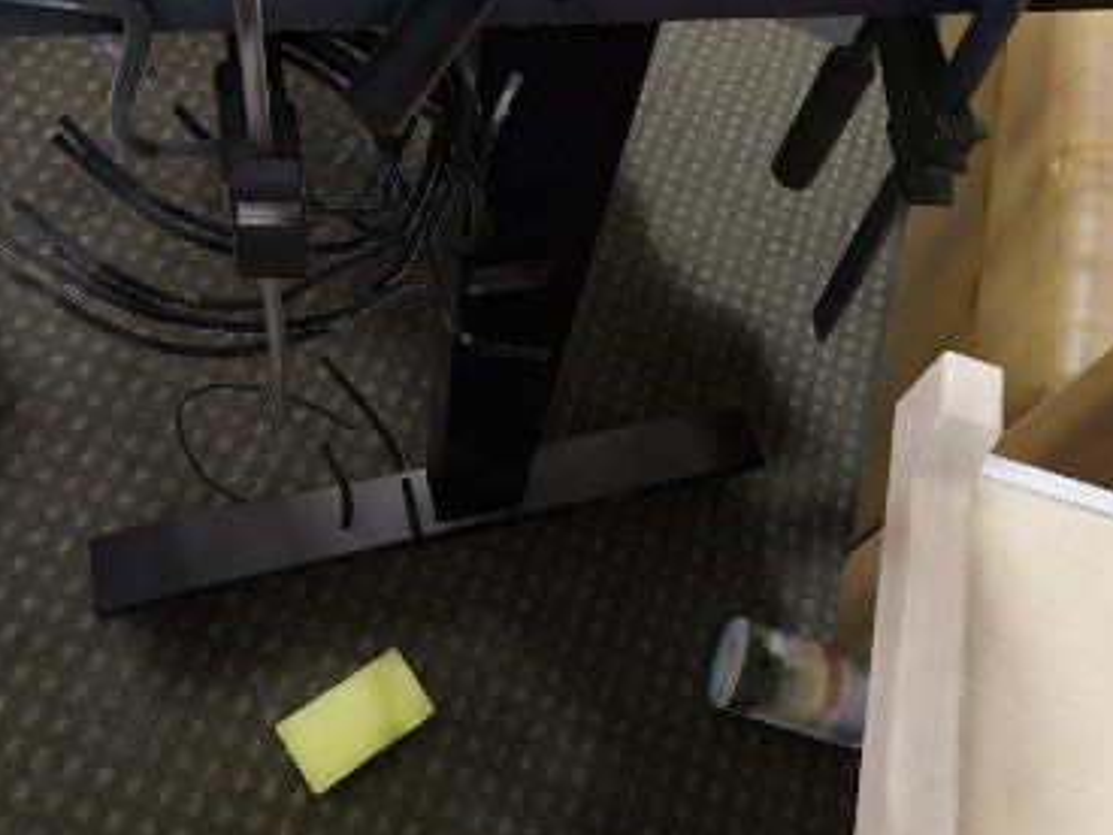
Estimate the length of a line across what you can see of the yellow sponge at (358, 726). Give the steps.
True size ≈ 6.9 cm
Opposite edges: (332, 687), (377, 753)
Apparent size = √((377 - 332)² + (753 - 687)²) = 80 px
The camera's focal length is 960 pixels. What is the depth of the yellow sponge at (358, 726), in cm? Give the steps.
Distance from the camera = focal length × true size / apparent size = 960 × 6.9 / 80 = 82.8 cm
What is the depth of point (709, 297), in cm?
117.6
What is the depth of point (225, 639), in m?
0.858
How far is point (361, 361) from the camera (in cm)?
101.8
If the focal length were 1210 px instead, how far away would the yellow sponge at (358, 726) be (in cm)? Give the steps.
Distance from the camera = focal length × true size / apparent size = 1210 × 6.9 / 80 = 104.4 cm
